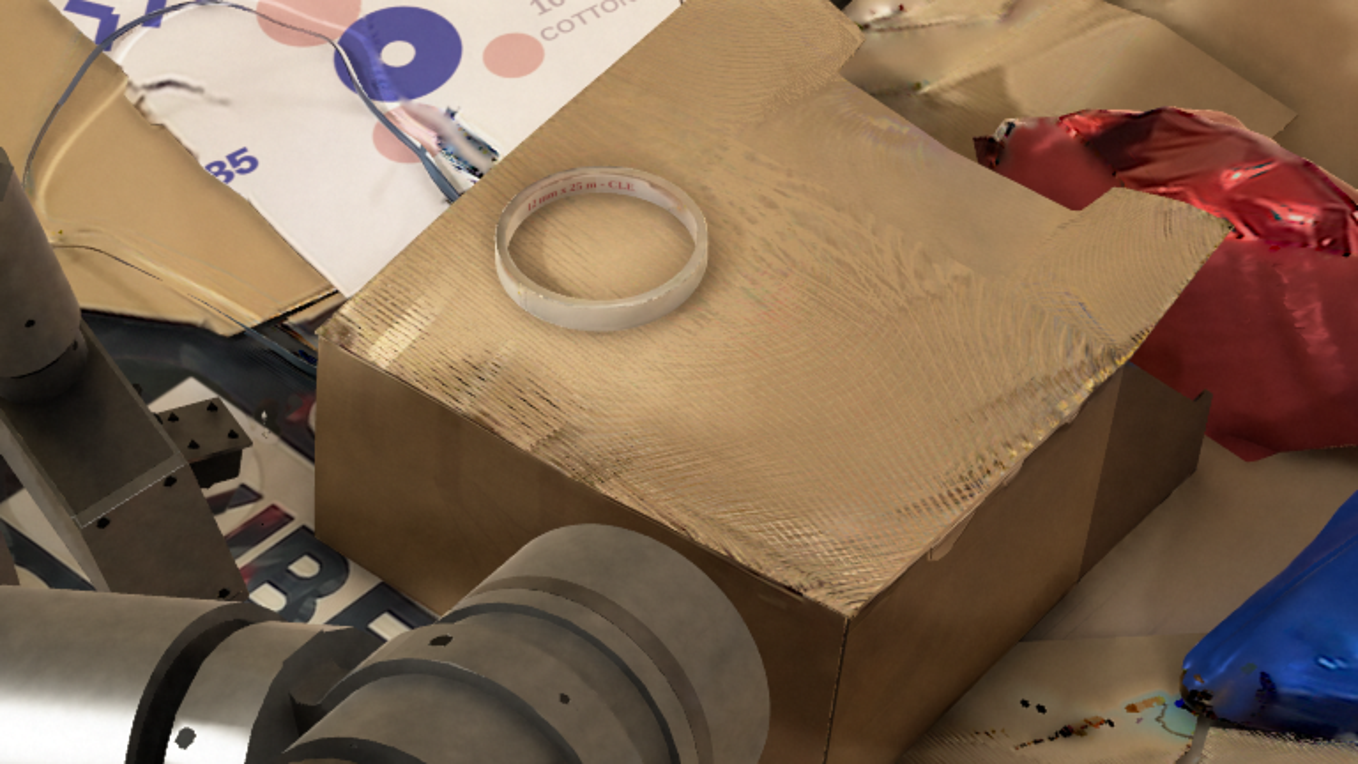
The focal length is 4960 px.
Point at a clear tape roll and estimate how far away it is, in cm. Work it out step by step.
Pixel: (640, 313)
Opposite edges: (495, 248), (706, 248)
Span in the image = 706 - 495 = 211 px
Real span ≈ 8.4 cm
Distance from the camera = focal length * real span / span in the image = 4960 * 8.4 / 211 = 197.5 cm
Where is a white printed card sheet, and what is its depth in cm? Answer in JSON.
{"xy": [230, 64], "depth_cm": 220.8}
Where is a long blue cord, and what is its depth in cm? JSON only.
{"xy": [370, 105], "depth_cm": 218.5}
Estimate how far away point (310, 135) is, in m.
2.18
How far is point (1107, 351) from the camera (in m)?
1.95
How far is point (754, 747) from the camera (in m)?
1.12
